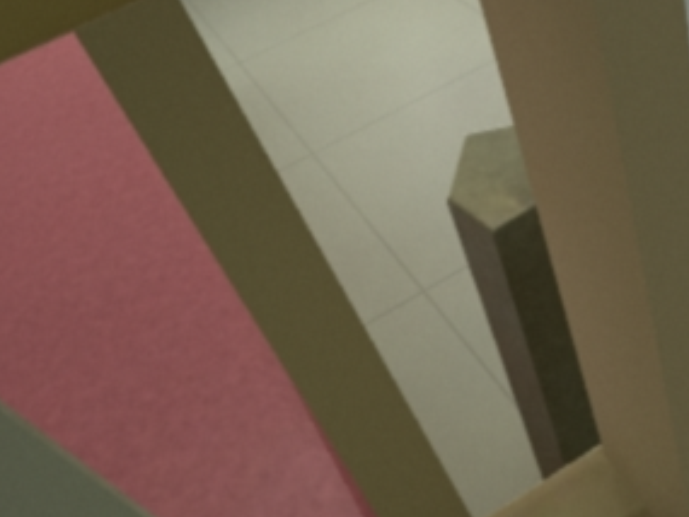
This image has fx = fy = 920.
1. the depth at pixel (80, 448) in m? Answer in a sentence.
It's 1.067 m away.
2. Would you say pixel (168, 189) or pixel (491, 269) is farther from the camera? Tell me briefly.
Looks like pixel (168, 189).
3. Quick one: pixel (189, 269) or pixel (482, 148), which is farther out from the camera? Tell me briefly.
Looks like pixel (189, 269).
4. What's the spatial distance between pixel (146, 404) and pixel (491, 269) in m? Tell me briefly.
Around 0.418 m, point to point.
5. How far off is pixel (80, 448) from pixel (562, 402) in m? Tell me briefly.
About 0.539 m, straight-line.
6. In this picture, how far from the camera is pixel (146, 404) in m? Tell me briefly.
Looks like 1.082 m.
